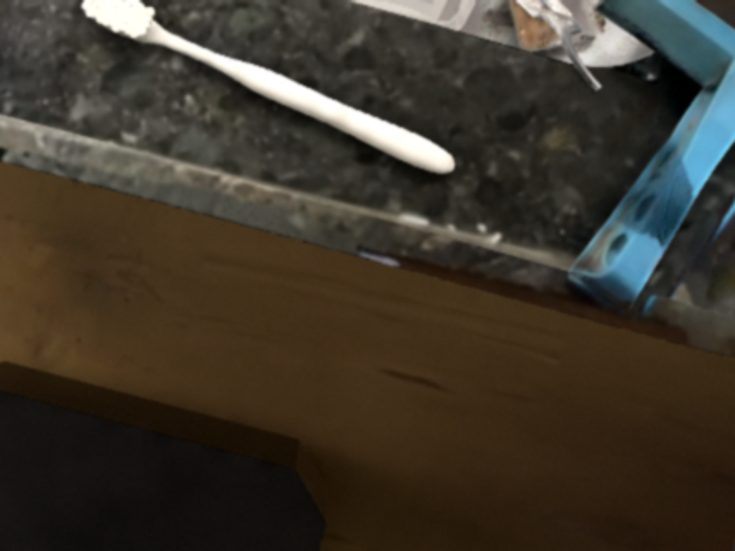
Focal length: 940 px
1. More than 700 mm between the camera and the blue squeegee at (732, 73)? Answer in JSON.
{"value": false}
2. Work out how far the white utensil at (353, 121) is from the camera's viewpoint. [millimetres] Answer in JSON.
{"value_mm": 442}
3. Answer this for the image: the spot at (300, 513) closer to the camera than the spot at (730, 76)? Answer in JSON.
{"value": false}
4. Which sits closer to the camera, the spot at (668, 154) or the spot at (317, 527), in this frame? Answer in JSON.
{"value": "spot at (668, 154)"}
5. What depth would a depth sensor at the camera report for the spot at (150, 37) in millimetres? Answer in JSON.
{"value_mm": 442}
